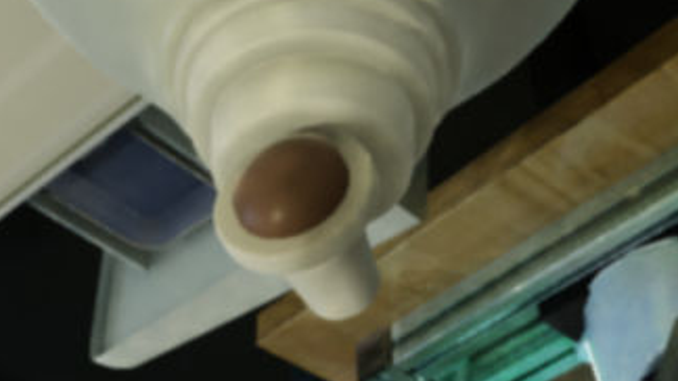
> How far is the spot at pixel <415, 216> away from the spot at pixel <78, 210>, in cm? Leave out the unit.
20.1
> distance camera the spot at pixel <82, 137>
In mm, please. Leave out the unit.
516
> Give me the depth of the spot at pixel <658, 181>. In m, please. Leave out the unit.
0.791
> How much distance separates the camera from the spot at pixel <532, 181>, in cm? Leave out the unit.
80.9
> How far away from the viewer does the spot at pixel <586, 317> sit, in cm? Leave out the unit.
82.8
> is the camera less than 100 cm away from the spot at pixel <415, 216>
Yes
